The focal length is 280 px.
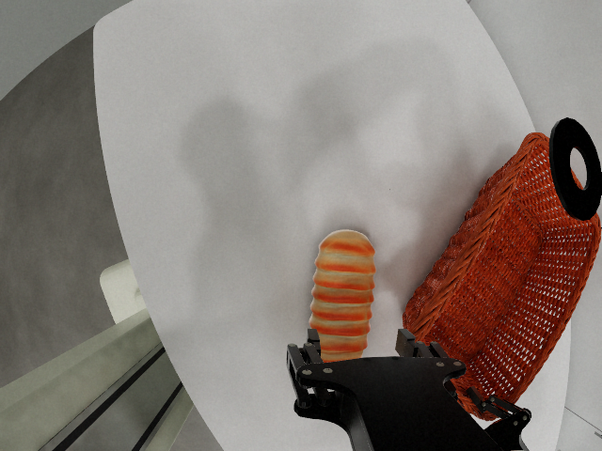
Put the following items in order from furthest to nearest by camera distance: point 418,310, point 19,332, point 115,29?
point 19,332 > point 115,29 > point 418,310

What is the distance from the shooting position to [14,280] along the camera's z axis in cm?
99.3

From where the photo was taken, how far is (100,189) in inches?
40.06

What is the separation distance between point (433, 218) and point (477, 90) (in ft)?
0.661

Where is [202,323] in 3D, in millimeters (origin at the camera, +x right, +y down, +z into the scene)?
(-113, 113, 300)

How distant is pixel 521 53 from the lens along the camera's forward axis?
0.897 ft

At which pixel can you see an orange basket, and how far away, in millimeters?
(440, 281), 248 millimeters

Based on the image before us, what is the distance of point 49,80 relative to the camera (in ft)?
3.290

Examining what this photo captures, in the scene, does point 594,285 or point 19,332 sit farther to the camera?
point 19,332

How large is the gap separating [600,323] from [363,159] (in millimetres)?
468

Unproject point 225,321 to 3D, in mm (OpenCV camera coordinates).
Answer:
(-86, 109, 301)

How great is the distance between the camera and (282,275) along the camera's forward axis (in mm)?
303

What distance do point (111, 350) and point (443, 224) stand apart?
472 mm

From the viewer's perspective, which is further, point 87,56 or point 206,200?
point 87,56

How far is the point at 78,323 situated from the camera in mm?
1010

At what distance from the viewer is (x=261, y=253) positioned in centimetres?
30.2

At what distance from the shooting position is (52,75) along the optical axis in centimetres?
100.3

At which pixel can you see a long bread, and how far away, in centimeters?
(349, 280), 26.1 centimeters

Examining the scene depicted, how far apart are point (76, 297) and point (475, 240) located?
147.7cm
